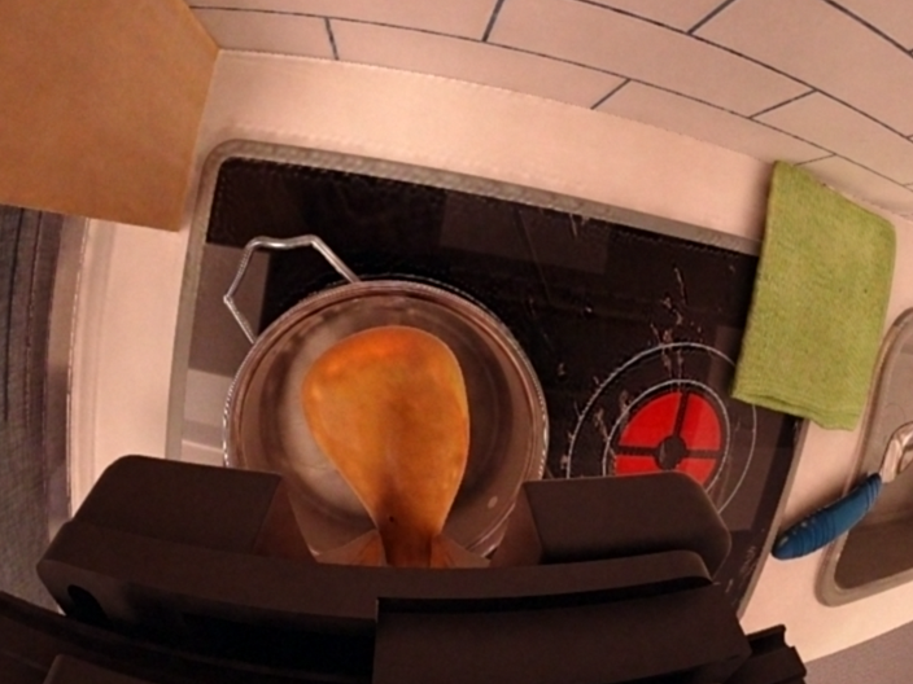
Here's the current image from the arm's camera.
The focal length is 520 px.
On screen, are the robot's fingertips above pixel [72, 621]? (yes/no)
Yes

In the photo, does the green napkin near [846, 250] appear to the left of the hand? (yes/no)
No

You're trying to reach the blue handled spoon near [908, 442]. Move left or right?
Right

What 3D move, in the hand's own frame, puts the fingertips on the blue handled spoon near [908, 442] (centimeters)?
29.6 cm right, 3.6 cm down and 4.7 cm forward

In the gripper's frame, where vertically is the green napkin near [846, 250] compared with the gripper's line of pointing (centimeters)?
7.2 cm up

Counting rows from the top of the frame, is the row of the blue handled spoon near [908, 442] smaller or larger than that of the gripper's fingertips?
Smaller

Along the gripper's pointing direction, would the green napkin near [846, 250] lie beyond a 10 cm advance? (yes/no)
No

